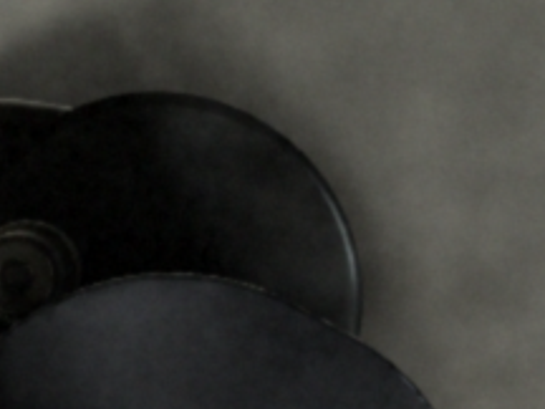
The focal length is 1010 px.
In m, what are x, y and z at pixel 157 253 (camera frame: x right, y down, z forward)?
(-0.013, 0.006, 0.112)

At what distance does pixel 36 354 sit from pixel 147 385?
0.011 metres

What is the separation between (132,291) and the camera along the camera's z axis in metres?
0.093

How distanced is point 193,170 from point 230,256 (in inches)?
0.41

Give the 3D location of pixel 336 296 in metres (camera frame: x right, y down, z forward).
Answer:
(0.007, 0.010, 0.113)

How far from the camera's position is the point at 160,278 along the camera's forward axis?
9.3 centimetres

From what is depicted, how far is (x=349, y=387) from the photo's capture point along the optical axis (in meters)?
0.094

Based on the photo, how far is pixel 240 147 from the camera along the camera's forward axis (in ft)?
0.370

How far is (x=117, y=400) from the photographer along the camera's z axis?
0.305ft

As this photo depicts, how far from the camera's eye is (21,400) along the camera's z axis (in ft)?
0.303

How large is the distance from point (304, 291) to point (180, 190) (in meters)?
0.018

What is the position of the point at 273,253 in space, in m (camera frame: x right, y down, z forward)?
(0.000, 0.006, 0.113)

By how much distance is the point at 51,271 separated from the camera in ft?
0.332

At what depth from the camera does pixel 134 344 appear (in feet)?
0.306

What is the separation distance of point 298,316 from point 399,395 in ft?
0.039

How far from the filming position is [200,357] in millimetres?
94

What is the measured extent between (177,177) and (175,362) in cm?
2.6
